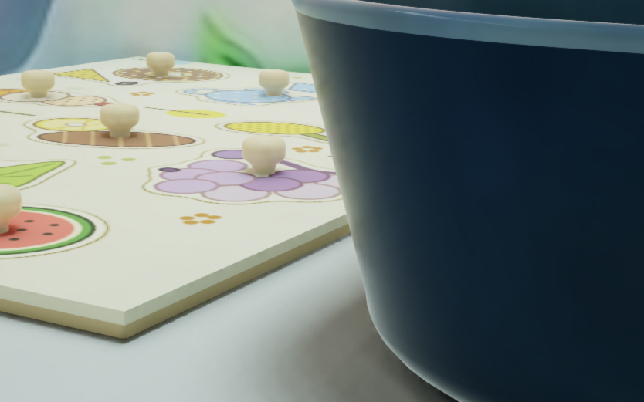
The direct distance between the wooden puzzle board seen at (211, 241) and point (391, 351) works out to 5.8 cm.
The camera sees the wooden puzzle board seen at (211, 241) at a depth of 24.2 cm.
Point (261, 377) sits 18.6 cm from the camera.
